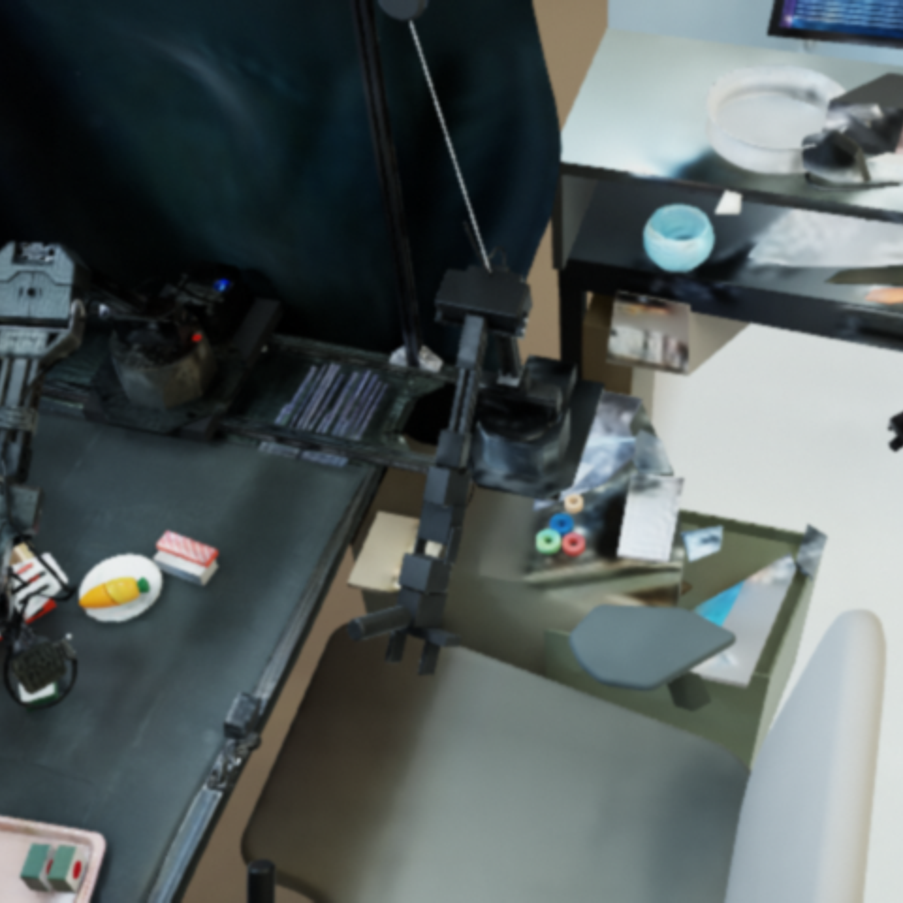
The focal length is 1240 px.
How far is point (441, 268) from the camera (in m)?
1.706
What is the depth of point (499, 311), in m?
1.349
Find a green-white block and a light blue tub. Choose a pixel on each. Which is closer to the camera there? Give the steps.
Green-white block: pixel (40, 858), depth ≈ 130.3 cm
Light blue tub: pixel (678, 230), depth ≈ 199.8 cm
Comparison: 130.3 < 199.8
Closer: green-white block
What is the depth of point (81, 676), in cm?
149.2
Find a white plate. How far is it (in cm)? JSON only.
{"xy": [93, 578], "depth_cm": 157.3}
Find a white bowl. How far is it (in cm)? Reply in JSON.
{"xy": [745, 111], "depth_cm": 187.7}
